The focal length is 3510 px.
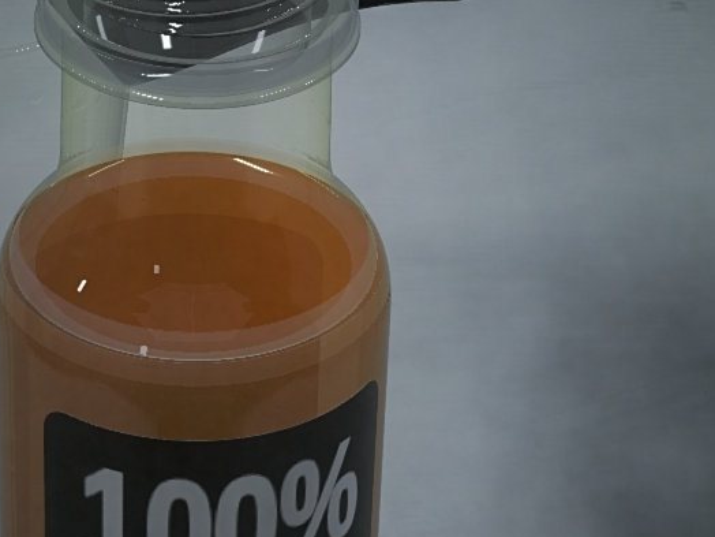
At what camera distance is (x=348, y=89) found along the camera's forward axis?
2.511ft

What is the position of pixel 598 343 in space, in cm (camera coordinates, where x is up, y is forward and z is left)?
(-1.5, 68.9, -4.7)

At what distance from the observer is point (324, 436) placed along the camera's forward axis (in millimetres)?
462

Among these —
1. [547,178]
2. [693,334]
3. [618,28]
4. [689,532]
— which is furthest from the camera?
[618,28]

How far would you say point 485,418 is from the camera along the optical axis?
2.187 ft

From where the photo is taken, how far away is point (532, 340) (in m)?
0.689

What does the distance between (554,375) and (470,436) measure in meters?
0.027

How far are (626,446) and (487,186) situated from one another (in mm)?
92

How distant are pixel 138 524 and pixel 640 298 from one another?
25.7cm

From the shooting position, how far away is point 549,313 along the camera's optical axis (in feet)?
2.286

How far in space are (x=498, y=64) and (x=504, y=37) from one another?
12 mm

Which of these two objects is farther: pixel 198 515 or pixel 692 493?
pixel 692 493

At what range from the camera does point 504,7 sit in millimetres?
798

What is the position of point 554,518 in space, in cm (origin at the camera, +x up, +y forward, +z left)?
(-4.6, 64.2, -3.6)

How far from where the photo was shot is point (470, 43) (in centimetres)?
78.4

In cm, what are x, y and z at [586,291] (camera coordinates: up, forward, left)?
(-0.5, 70.4, -4.6)

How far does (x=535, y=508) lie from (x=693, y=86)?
0.159 m

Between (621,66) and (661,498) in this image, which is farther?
(621,66)

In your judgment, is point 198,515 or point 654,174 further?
point 654,174

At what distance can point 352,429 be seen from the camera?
467 mm

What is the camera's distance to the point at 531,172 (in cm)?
74.0

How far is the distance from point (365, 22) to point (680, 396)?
0.152 m

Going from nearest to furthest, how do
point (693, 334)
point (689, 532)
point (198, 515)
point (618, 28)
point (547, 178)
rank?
1. point (198, 515)
2. point (689, 532)
3. point (693, 334)
4. point (547, 178)
5. point (618, 28)
